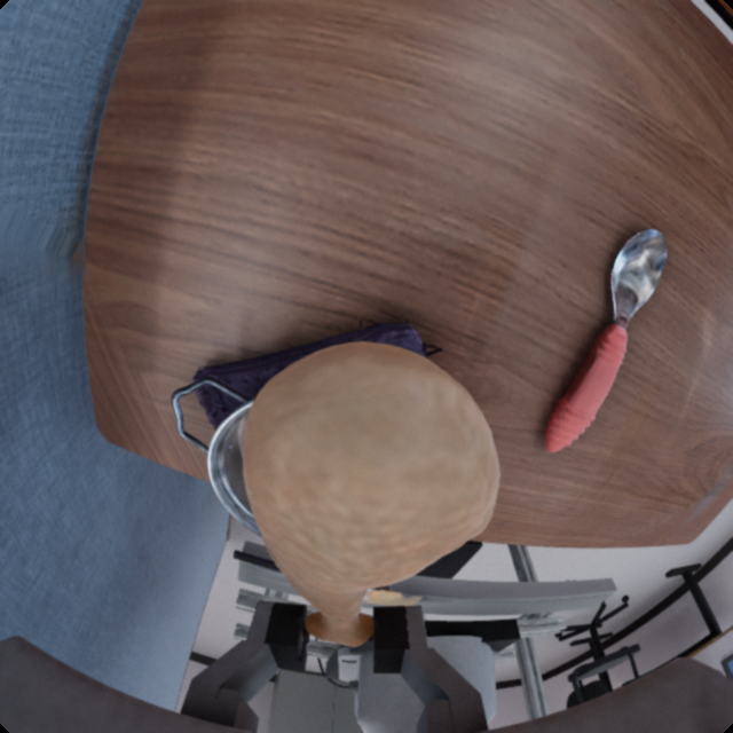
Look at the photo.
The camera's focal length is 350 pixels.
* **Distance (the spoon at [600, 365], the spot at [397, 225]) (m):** 0.11
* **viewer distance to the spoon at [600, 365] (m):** 0.14
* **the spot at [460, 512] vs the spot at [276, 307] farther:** spot at [276, 307]
